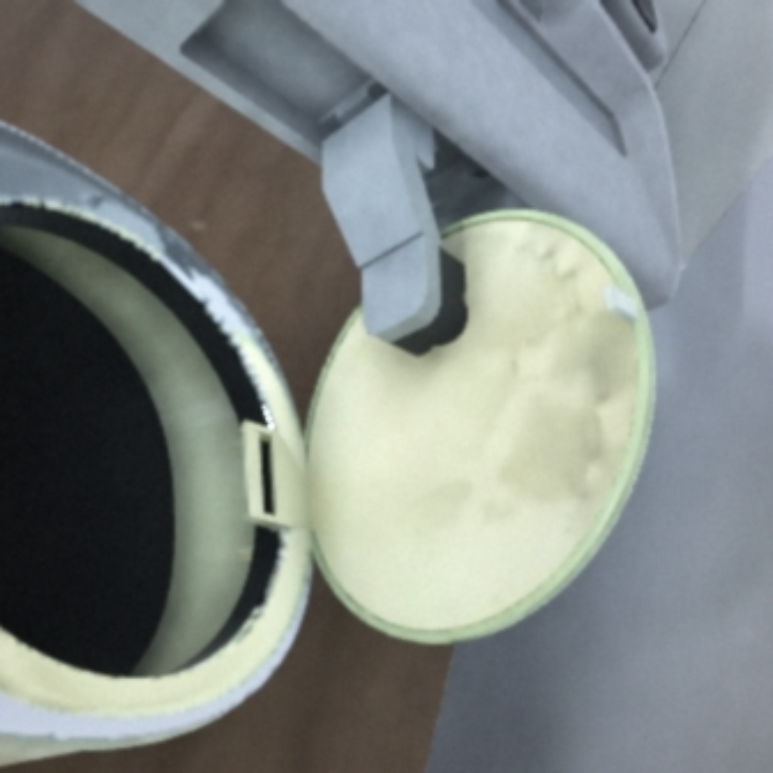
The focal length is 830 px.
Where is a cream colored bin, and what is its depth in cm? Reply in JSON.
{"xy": [155, 596], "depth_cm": 19.7}
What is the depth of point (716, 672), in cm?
23.0
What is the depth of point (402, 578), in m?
0.173
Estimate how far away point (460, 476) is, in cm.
16.8
